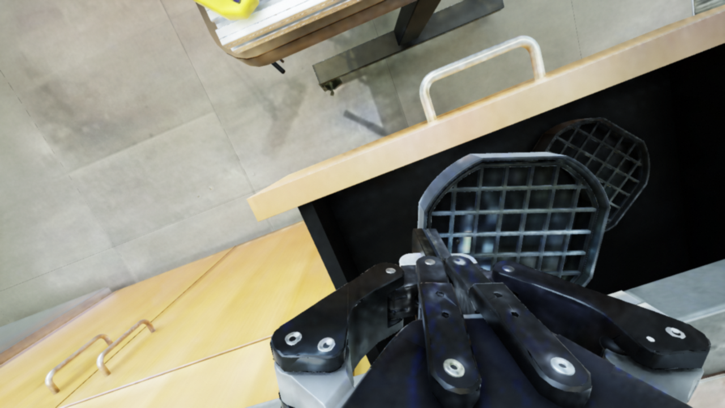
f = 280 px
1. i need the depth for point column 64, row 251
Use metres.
1.085
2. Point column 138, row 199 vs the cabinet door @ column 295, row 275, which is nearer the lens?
cabinet door @ column 295, row 275
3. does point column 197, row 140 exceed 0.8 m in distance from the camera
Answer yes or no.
yes
